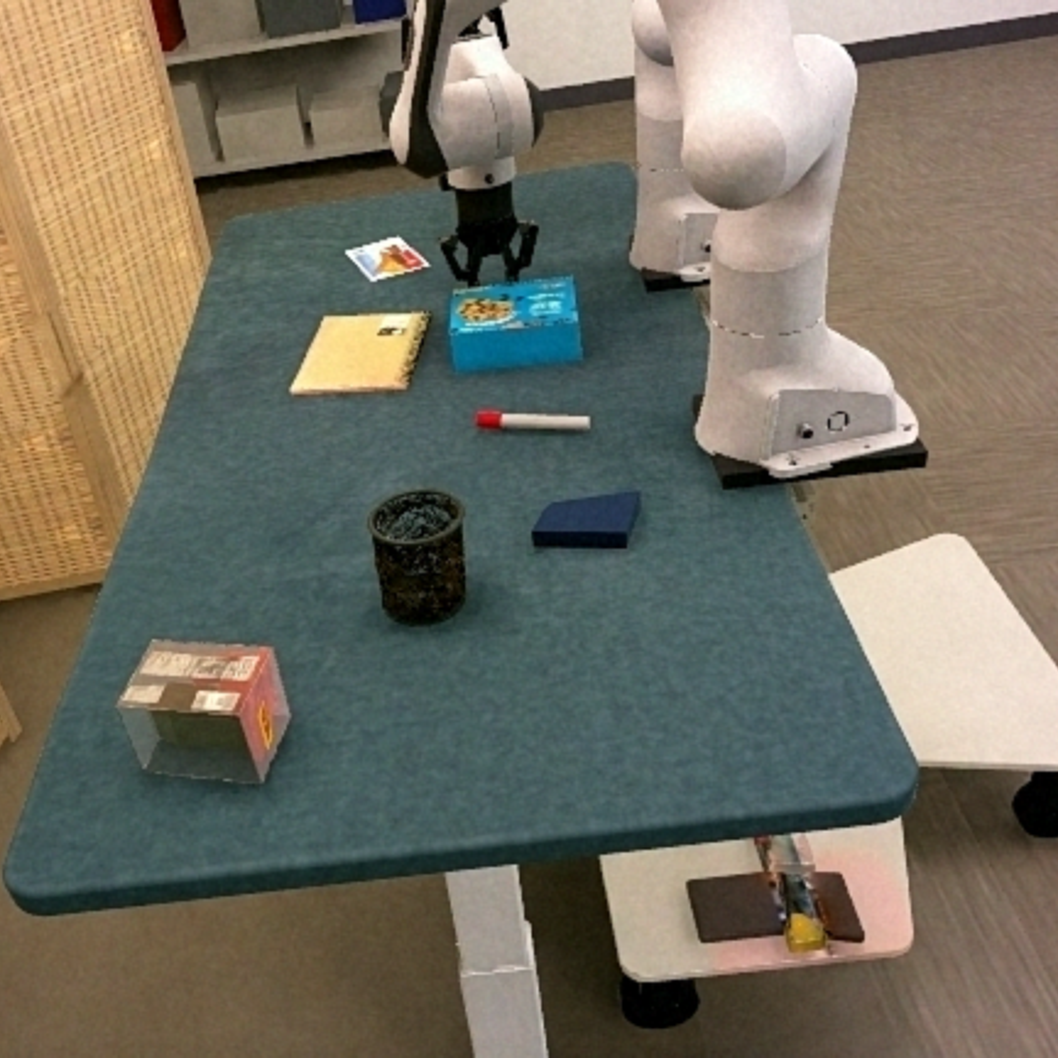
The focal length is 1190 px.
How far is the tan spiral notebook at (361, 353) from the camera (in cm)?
163.5
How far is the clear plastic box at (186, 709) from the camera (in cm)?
101.3
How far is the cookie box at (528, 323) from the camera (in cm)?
148.0
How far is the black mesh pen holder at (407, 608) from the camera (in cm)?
112.2
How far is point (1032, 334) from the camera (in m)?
2.879
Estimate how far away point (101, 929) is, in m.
1.808
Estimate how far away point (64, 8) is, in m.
2.148
